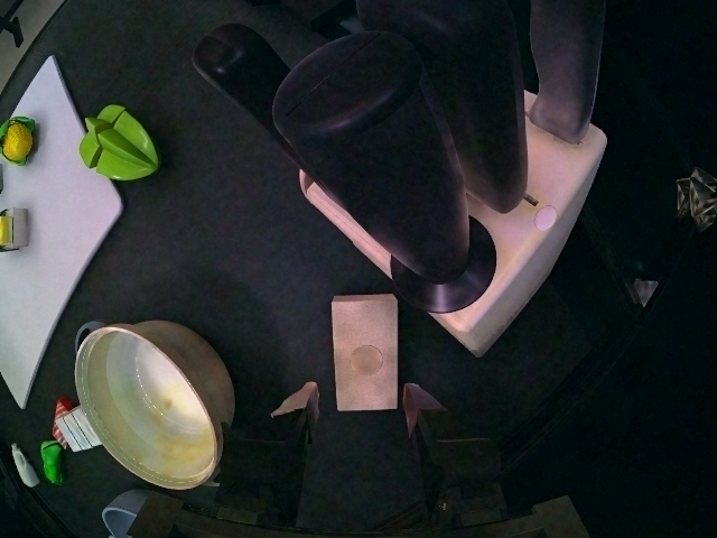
- Work out which of the black-handled utensil @ column 357, row 84 and point column 540, row 142 is closer to the camera.
a) point column 540, row 142
b) the black-handled utensil @ column 357, row 84
- b) the black-handled utensil @ column 357, row 84
- Determine the distance from the black-handled utensil @ column 357, row 84 to the cream container @ column 152, row 411.
a) 285 mm
b) 549 mm
- a) 285 mm
- depth of the green vegetable @ column 55, row 450
a) 428 mm
b) 201 mm
- b) 201 mm
- Can you tell how far the rectangular block @ column 376, row 332 is from the camera?
a) 85 mm
b) 179 mm
- b) 179 mm
- Of the toy knife @ column 571, row 80 and the cream container @ column 152, row 411, which is a longer way from the camera?
a) the toy knife
b) the cream container
- b) the cream container
